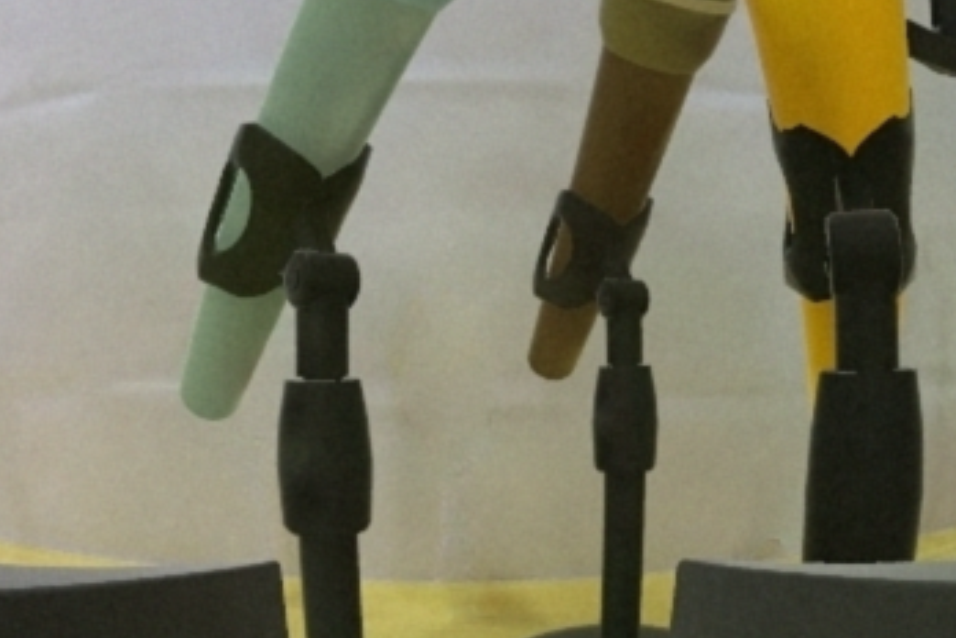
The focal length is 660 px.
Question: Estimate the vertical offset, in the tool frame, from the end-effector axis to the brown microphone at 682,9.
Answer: up by 123 millimetres

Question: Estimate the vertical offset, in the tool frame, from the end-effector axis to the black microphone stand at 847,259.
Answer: up by 46 millimetres

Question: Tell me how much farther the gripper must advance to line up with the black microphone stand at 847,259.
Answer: approx. 27 millimetres

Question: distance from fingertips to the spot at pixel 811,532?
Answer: approx. 67 millimetres

